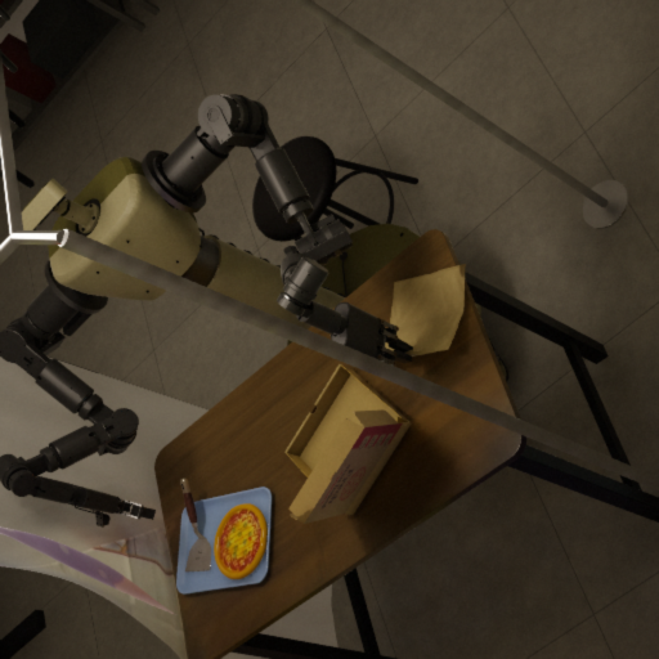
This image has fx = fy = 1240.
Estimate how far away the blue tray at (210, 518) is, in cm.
293.3
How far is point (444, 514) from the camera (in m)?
3.456
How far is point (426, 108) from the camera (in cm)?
400.3
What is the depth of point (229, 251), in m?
2.945
